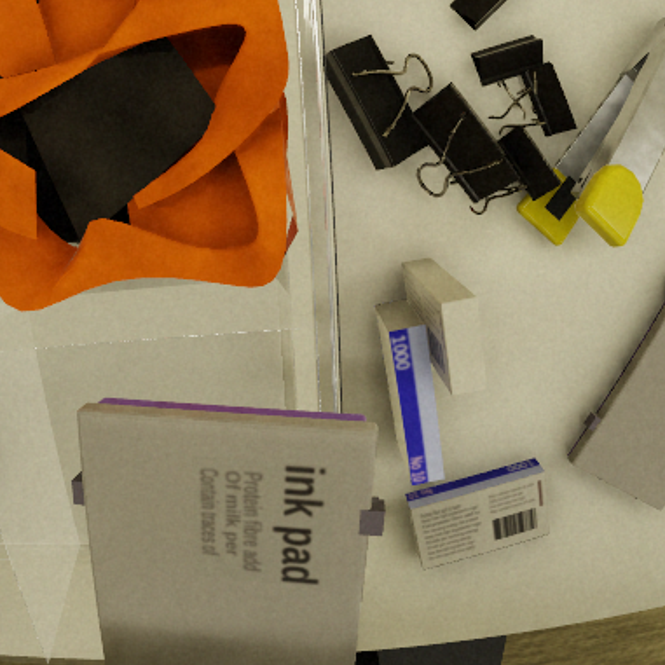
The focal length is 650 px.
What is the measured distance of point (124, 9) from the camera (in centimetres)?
14.8

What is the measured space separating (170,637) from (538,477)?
156 millimetres

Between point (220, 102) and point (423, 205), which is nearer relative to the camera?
point (220, 102)

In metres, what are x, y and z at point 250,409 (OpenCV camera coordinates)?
(-0.015, 0.014, 0.119)

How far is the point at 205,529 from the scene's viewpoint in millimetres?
117

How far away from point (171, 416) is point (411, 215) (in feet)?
0.404

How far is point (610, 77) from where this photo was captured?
200 millimetres

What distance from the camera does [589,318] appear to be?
22.6 cm

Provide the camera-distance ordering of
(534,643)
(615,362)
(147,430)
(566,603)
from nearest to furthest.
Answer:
(147,430) < (615,362) < (566,603) < (534,643)

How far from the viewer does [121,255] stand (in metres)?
0.157

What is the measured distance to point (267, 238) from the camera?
152 mm

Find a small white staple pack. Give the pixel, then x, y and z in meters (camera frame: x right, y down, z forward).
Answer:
(458, 320), at (0.032, -0.003, 0.165)

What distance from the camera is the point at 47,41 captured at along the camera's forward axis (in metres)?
0.144

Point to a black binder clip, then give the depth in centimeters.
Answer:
[461,140], 19.7 centimeters

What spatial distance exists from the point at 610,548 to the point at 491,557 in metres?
0.058

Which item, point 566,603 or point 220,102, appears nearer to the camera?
point 220,102

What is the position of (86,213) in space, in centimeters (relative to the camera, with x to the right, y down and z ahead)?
(-6.2, -3.1, 15.5)

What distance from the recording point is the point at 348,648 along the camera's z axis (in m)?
0.121

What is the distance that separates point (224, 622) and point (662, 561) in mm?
234

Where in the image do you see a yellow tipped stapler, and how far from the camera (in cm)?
(643, 96), 17.7 cm
